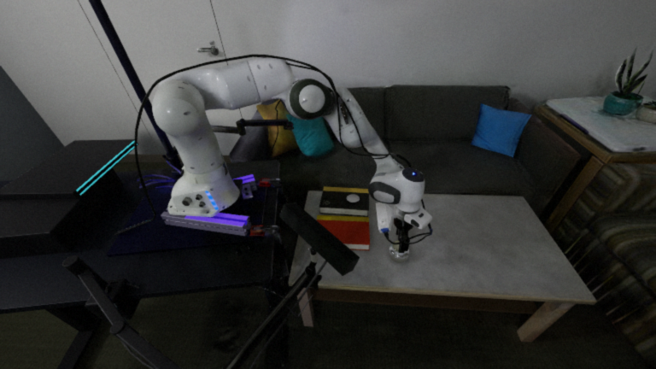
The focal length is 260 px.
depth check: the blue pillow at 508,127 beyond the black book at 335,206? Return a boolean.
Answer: true
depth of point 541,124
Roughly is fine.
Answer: Looks like 5ft.
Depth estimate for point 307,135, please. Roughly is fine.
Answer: Its depth is about 5ft.
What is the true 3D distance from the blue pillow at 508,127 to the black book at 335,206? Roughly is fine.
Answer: Looks like 4ft.
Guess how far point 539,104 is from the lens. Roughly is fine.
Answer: I'd estimate 6ft.
